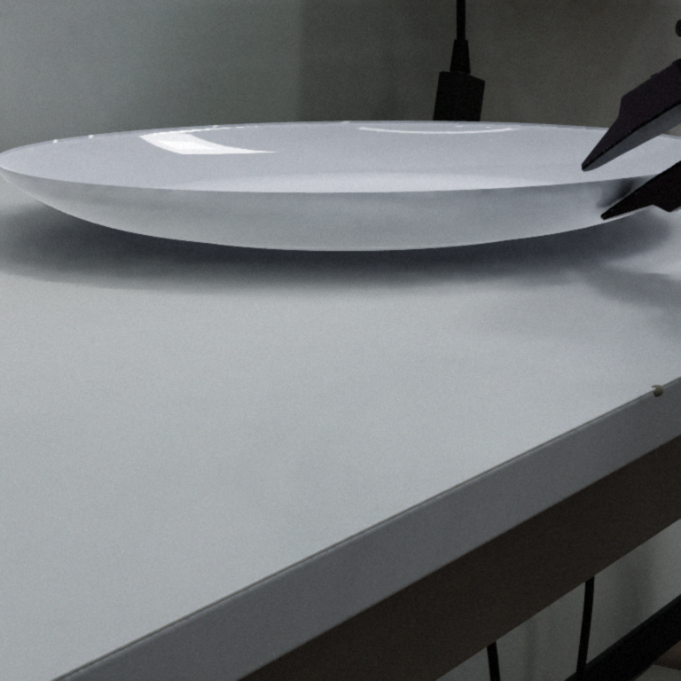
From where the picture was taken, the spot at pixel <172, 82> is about 104.2 cm away.
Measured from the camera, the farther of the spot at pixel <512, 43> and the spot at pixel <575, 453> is the spot at pixel <512, 43>.
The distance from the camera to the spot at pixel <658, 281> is 48.0 cm.
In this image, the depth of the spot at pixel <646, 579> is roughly 181.9 cm.
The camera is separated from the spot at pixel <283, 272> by 50.4 cm.
